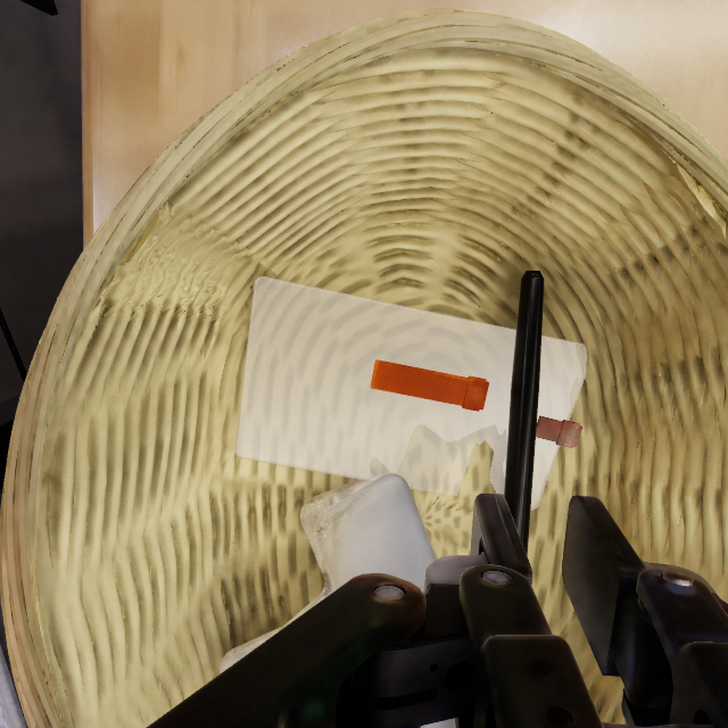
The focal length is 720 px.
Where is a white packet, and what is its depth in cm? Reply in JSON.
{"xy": [311, 354], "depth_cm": 18.9}
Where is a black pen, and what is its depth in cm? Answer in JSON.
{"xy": [520, 489], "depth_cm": 18.9}
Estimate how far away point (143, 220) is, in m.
0.132
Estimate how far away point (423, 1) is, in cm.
18.3
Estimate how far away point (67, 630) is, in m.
0.158
